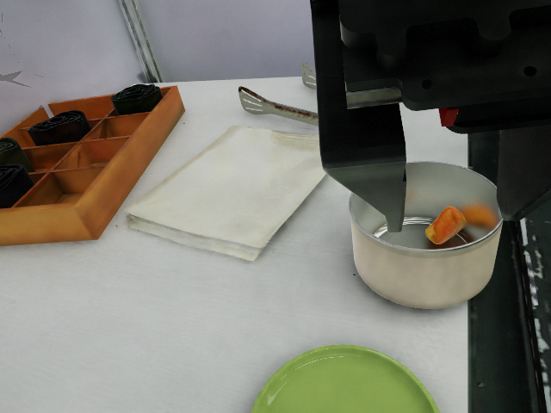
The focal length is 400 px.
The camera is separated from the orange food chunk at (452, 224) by 33.2 cm.
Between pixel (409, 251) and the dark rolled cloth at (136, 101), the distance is 52.5 cm.
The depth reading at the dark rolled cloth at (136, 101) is 64.7 cm.
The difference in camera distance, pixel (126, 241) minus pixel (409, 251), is 17.8 cm.
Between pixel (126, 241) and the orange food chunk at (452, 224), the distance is 33.6 cm.
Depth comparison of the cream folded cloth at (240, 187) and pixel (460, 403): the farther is the cream folded cloth at (240, 187).
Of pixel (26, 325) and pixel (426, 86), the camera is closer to pixel (426, 86).
